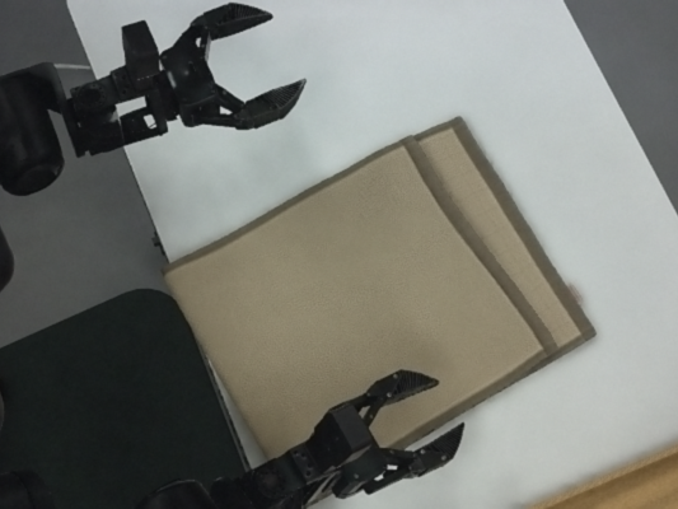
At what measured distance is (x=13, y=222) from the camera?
102.17 inches

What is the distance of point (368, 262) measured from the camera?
1702 millimetres

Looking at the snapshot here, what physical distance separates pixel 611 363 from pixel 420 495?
0.909ft

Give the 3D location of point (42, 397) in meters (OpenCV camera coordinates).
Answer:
(-0.454, 0.219, 2.155)

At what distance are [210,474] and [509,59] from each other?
77.6 centimetres

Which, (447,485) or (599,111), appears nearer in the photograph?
(447,485)

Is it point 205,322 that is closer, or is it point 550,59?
point 205,322

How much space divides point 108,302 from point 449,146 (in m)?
0.70

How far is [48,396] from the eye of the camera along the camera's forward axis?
2.15 metres

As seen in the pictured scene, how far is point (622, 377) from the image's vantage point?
1656 millimetres

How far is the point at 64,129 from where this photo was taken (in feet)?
8.72

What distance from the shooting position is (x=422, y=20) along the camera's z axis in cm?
181.9

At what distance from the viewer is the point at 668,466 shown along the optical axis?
1.61 metres

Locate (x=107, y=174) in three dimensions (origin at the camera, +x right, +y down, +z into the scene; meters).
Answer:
(-0.432, -0.148, 2.623)

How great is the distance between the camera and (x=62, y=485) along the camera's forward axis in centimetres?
210.9

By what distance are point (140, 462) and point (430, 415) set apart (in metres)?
0.64

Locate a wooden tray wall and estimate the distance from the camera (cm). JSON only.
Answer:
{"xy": [555, 499], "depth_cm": 158.7}
